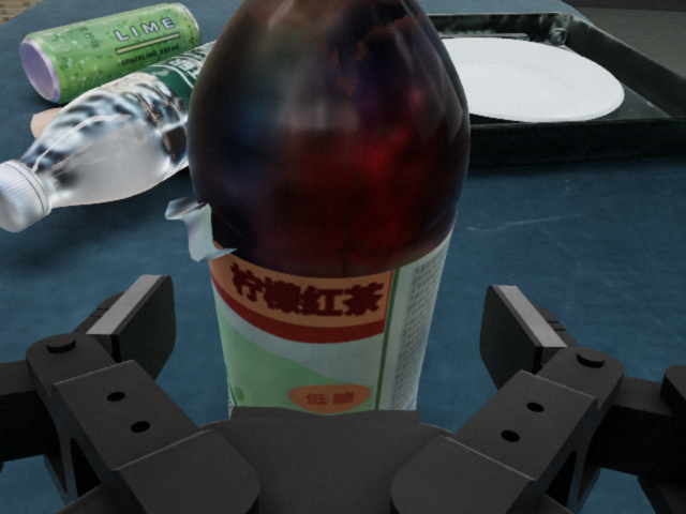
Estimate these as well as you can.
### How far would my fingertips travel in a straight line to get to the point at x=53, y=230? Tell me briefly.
About 9.1 inches from the point at x=53, y=230.

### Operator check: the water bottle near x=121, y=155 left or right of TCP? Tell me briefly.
Left, as far as I can tell.

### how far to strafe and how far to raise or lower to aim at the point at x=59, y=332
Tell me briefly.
About 5.1 inches left and 2.1 inches down.

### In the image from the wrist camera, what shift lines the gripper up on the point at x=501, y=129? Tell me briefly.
Approximately 4.5 inches right and 1.0 inches up.

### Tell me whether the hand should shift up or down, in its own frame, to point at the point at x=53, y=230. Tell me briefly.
Move the gripper down.

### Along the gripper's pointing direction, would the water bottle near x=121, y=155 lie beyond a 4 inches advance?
Yes.

